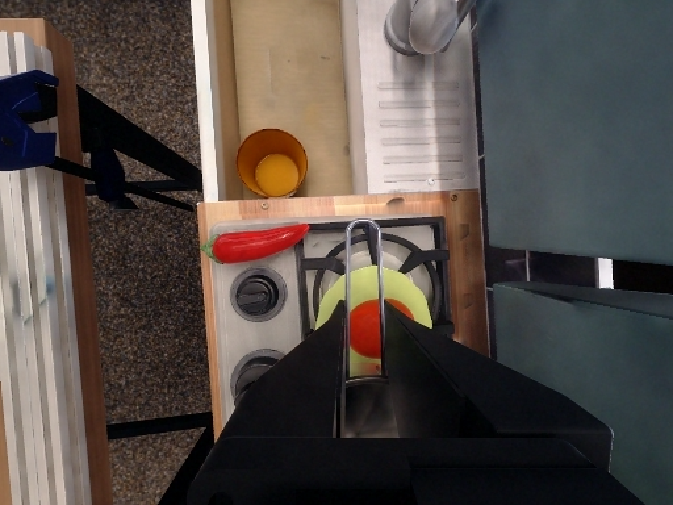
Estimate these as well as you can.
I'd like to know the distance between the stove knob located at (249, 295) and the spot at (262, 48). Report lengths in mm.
That's roughly 331 millimetres.
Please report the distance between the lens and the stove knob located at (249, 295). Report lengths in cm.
Depth: 18.4 centimetres.
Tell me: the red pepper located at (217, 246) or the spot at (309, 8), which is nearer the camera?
Should be the red pepper located at (217, 246).
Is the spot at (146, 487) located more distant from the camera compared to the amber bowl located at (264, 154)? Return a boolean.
true
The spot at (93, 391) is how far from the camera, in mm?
Approximately 221 millimetres.
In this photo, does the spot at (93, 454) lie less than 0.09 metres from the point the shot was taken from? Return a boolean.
false
